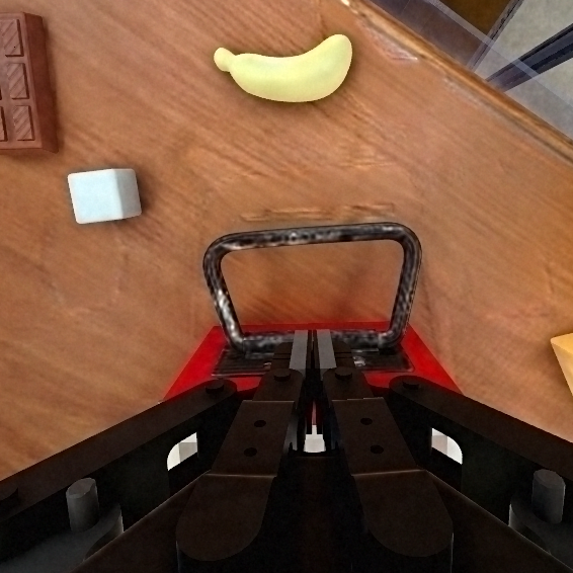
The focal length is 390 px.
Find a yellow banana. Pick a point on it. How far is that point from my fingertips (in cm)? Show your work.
Where the fingertips would meet: at (313, 360), depth ≈ 15.1 cm
Yellow banana: at (329, 65), depth ≈ 18.6 cm
Ahead = object depth - fingertip depth = 18.6 - 15.1 = 3.5 cm
Right of the fingertips ≈ 0.8 cm
Down from the fingertips ≈ -13.0 cm
Total distance = √(ahead² + right² + down²) = √(3.5² + 0.8² + (-13.0)²) = 13.5 cm
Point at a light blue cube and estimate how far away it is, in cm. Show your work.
Pixel: (120, 194)
Edges: (101, 170), (107, 220)
Size in pixels = √((107 - 101)² + (220 - 170)²) = 50 px
True size ≈ 2.5 cm
Depth = focal length · true size / size in pixels = 390 · 2.5 / 50 = 19.5 cm
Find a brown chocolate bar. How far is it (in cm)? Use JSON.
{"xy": [10, 42], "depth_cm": 19.3}
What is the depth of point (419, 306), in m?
0.226
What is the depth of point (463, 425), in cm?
8.8
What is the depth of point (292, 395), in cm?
10.3
